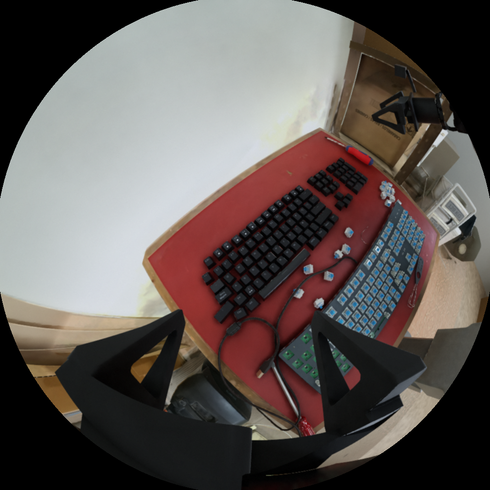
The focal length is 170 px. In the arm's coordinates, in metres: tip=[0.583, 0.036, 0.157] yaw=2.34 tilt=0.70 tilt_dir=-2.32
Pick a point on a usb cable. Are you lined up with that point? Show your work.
Usb cable: at (265, 365)
Going straight down, the gripper lands at: (254, 312)
Error right in the image ≈ 0.021 m
Error up in the image ≈ -0.090 m
Image right, in the arm's axes = (cos(yaw), sin(yaw)) = (cos(2.34), sin(2.34)) = (-0.696, 0.718)
Image up, in the arm's axes = (-sin(yaw), cos(yaw)) = (-0.718, -0.696)
Move = error right × image right + error up × image up = 0.021 × (-0.696, 0.718) + (-0.090) × (-0.718, -0.696) = (0.050, 0.078) m
New position = tip + move = (0.583, 0.036) + (0.050, 0.078) = (0.633, 0.114) m
Length of the move = √(0.050² + 0.078²) = 0.093 m
Lined up (within 0.02 m)? 0.093 ≥ 0.02, so no
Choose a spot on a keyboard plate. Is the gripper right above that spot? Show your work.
Keyboard plate: at (368, 311)
Going straight down, the gripper lands at: (254, 312)
Error right in the image ≈ 0.199 m
Error up in the image ≈ -0.010 m
Image right, in the arm's axes = (cos(yaw), sin(yaw)) = (cos(2.34), sin(2.34)) = (-0.696, 0.718)
Image up, in the arm's axes = (-sin(yaw), cos(yaw)) = (-0.718, -0.696)
Move = error right × image right + error up × image up = 0.199 × (-0.696, 0.718) + (-0.010) × (-0.718, -0.696) = (-0.131, 0.150) m
New position = tip + move = (0.583, 0.036) + (-0.131, 0.150) = (0.452, 0.186) m
Length of the move = √((-0.131)² + 0.150²) = 0.199 m
Lined up (within 0.02 m)? 0.199 ≥ 0.02, so no
